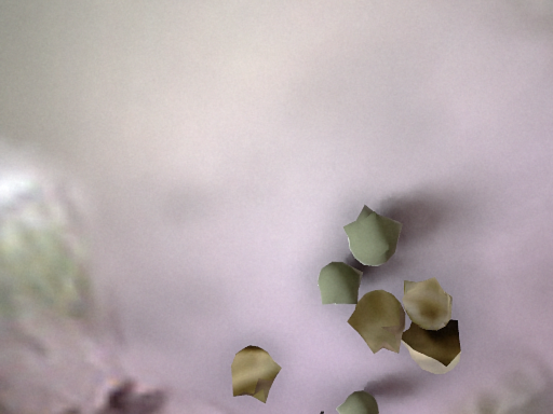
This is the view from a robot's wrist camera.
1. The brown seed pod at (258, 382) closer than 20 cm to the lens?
Yes
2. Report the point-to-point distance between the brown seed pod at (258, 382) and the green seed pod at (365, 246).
5 cm
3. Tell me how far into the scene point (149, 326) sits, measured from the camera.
13 cm
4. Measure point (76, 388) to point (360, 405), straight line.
9 cm
